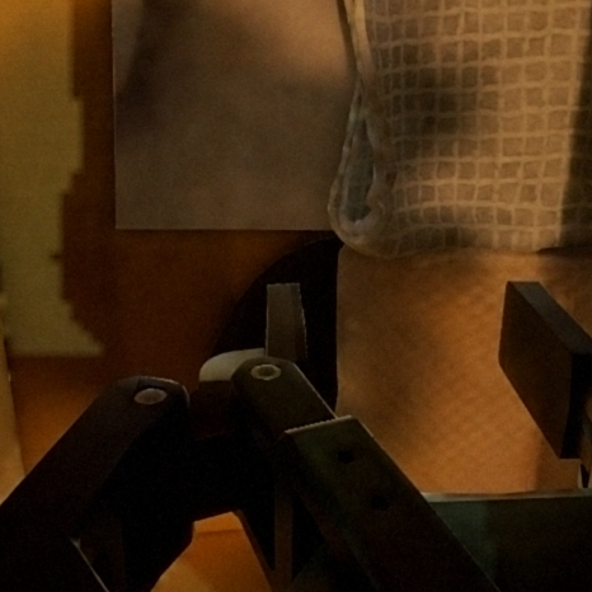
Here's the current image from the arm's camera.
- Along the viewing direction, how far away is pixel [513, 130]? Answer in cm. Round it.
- The camera is separated from pixel [513, 130] by 38 centimeters.
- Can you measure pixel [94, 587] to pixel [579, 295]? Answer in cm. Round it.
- The estimated distance from pixel [579, 295] to pixel [94, 587] is 38 centimeters.
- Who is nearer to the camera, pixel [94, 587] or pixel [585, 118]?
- Between pixel [94, 587] and pixel [585, 118], the lens is nearest to pixel [94, 587].
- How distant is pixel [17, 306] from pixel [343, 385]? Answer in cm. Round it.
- Pixel [343, 385] and pixel [17, 306] sit about 19 centimeters from each other.
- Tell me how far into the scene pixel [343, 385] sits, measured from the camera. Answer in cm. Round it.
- The distance from the camera to pixel [343, 385] is 42 centimeters.
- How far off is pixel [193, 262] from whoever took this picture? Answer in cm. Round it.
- Pixel [193, 262] appears at a camera distance of 43 centimeters.
